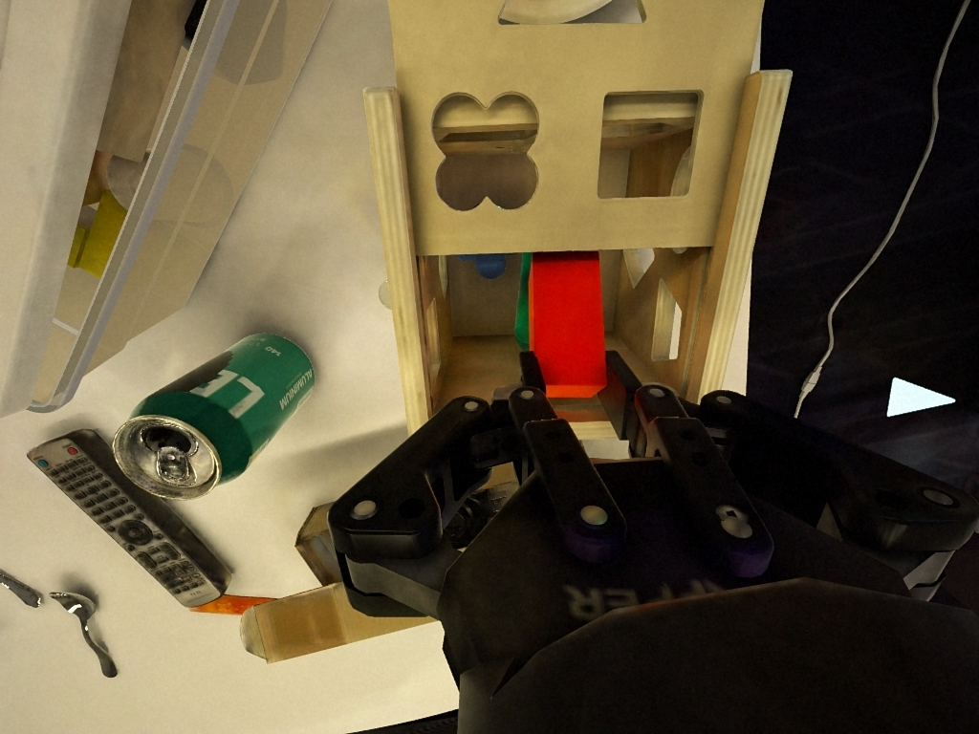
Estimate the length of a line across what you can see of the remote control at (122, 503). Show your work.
Actual size ≈ 20.2 cm
Opposite edges: (54, 437), (220, 597)
Apparent size = √((220 − 54)² + (597 − 437)²) = 231 px
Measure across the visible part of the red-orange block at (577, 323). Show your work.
Actual size ≈ 3.1 cm
Opposite edges: (529, 326), (603, 322)
Apparent size = √((603 − 529)² + (326 − 322)²) = 74 px
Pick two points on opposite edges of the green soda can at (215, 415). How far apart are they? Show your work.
Actual size ≈ 6.7 cm
Opposite edges: (189, 371), (247, 468)
Apparent size = √((247 − 189)² + (468 − 371)²) = 113 px
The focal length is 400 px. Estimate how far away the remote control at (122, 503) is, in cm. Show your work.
Depth = focal length × actual size ÷ apparent size = 400 × 20.2 ÷ 231 = 35.0 cm
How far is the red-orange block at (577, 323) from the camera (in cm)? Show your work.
Depth = focal length × actual size ÷ apparent size = 400 × 3.1 ÷ 74 = 16.8 cm
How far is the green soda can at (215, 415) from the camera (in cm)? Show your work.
Depth = focal length × actual size ÷ apparent size = 400 × 6.7 ÷ 113 = 23.7 cm
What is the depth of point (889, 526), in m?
0.078
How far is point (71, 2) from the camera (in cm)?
12.7
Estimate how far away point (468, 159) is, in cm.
25.0
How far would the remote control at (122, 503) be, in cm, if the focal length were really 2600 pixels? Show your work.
Depth = focal length × actual size ÷ apparent size = 2600 × 20.2 ÷ 231 = 227.4 cm
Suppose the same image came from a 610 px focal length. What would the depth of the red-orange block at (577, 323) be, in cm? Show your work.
Depth = focal length × actual size ÷ apparent size = 610 × 3.1 ÷ 74 = 25.6 cm
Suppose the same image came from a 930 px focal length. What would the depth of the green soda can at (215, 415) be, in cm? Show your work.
Depth = focal length × actual size ÷ apparent size = 930 × 6.7 ÷ 113 = 55.1 cm
